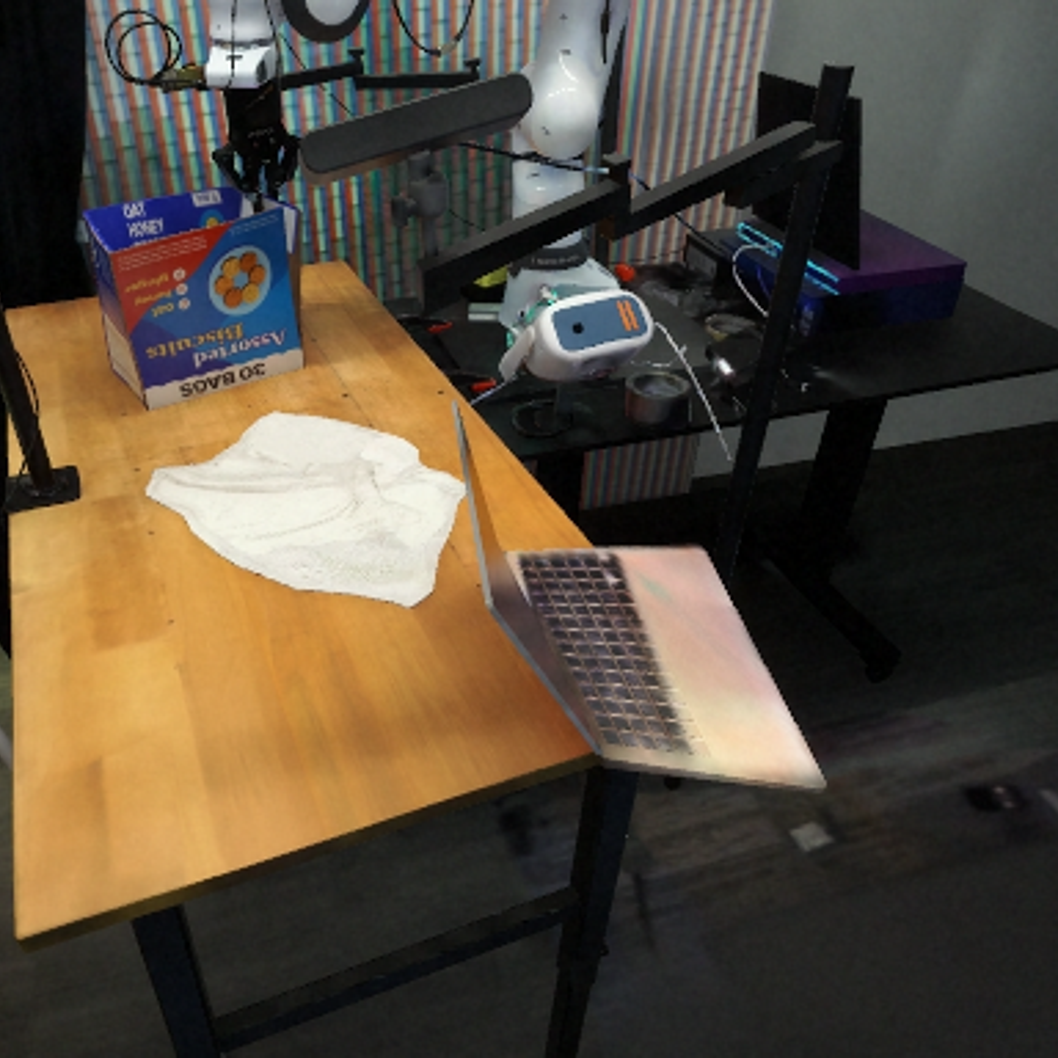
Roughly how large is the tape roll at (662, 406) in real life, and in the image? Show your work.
Actual span ≈ 9.3 cm
Opposite edges: (625, 400), (690, 400)
Span in pixels = 690 - 625 = 65 px
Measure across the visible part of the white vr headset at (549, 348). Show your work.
Actual span ≈ 16.6 cm
Opposite edges: (506, 328), (611, 378)
Span in pixels = √((611 - 506)² + (378 - 328)²) = 116 px
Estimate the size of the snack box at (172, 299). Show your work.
Actual span ≈ 27.3 cm
Opposite edges: (102, 312), (299, 278)
Span in pixels = √((299 - 102)² + (312 - 278)²) = 200 px
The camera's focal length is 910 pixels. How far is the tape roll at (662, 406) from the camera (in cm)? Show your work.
Distance from the camera = focal length · actual span / span in pixels = 910 · 9.3 / 65 = 130.2 cm
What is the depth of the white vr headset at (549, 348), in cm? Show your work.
Distance from the camera = focal length · actual span / span in pixels = 910 · 16.6 / 116 = 130.2 cm
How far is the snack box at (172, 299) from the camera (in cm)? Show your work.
Distance from the camera = focal length · actual span / span in pixels = 910 · 27.3 / 200 = 124.2 cm
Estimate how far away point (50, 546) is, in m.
1.01
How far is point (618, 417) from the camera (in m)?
1.39
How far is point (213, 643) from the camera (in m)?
0.88
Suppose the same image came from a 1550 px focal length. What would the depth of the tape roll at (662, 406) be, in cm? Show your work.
Distance from the camera = focal length · actual span / span in pixels = 1550 · 9.3 / 65 = 221.8 cm
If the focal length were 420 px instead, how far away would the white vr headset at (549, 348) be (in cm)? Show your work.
Distance from the camera = focal length · actual span / span in pixels = 420 · 16.6 / 116 = 60.1 cm
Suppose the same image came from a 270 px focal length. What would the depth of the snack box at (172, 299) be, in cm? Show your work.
Distance from the camera = focal length · actual span / span in pixels = 270 · 27.3 / 200 = 36.9 cm
